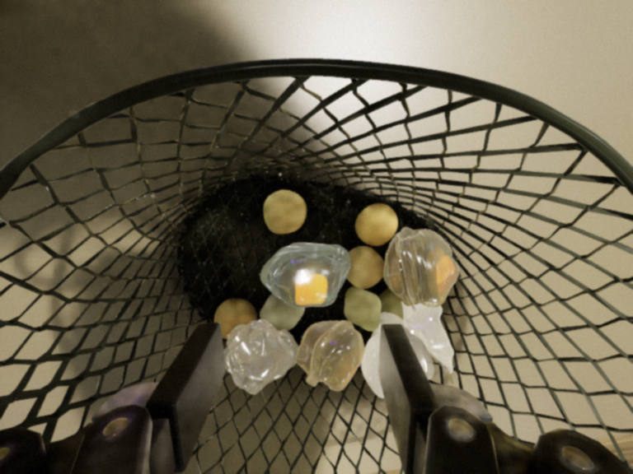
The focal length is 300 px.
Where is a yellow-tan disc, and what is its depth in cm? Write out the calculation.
Position in the image: (278, 210)
Edge pixels: (263, 212), (306, 212)
Size in pixels = 306 − 263 = 43 px
Real size ≈ 2.3 cm
Distance from the camera = focal length × real size / size in pixels = 300 × 2.3 / 43 = 16.0 cm
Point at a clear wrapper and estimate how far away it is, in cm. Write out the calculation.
Position in the image: (260, 342)
Edge pixels: (227, 371), (289, 332)
Size in pixels = √((289 − 227)² + (371 − 332)²) = 73 px
Real size ≈ 3.9 cm
Distance from the camera = focal length × real size / size in pixels = 300 × 3.9 / 73 = 16.0 cm
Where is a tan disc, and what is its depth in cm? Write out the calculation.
Position in the image: (363, 259)
Edge pixels: (364, 288), (367, 246)
Size in pixels = √((367 − 364)² + (288 − 246)²) = 42 px
Real size ≈ 2.5 cm
Distance from the camera = focal length × real size / size in pixels = 300 × 2.5 / 42 = 17.9 cm
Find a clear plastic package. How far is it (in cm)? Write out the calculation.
Position in the image: (344, 346)
Edge pixels: (323, 382), (336, 321)
Size in pixels = √((336 − 323)² + (382 − 321)²) = 62 px
Real size ≈ 3.4 cm
Distance from the camera = focal length × real size / size in pixels = 300 × 3.4 / 62 = 16.5 cm
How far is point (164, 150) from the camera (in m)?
0.166
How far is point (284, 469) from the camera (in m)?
0.225
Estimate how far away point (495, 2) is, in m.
0.148
